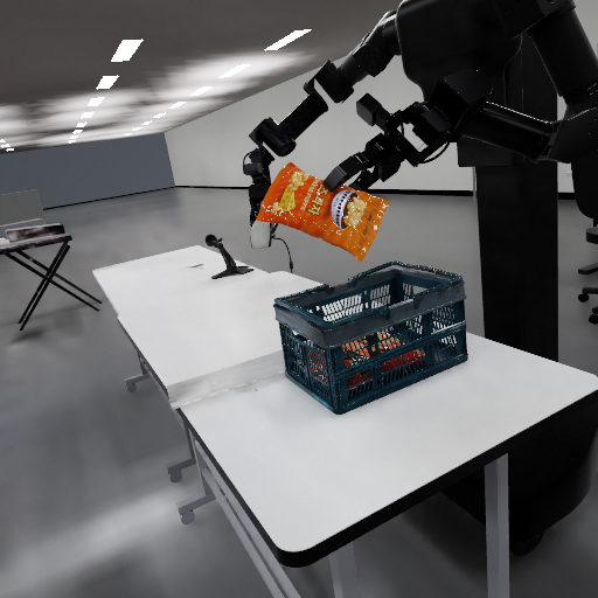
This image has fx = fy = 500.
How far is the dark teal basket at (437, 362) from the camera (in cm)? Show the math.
Actual span ≈ 35.3 cm
Opposite edges: (285, 364), (464, 306)
Span in the image = √((464 - 285)² + (364 - 306)²) = 188 px
Depth = focal length · actual span / span in the image = 500 · 35.3 / 188 = 93.9 cm
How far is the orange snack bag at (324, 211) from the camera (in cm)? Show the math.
Actual span ≈ 22.2 cm
Opposite edges: (268, 189), (377, 232)
Span in the image = √((377 - 268)² + (232 - 189)²) = 117 px
Depth = focal length · actual span / span in the image = 500 · 22.2 / 117 = 94.9 cm
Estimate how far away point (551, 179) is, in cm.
133.8
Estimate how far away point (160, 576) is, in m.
1.521
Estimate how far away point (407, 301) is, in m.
0.844
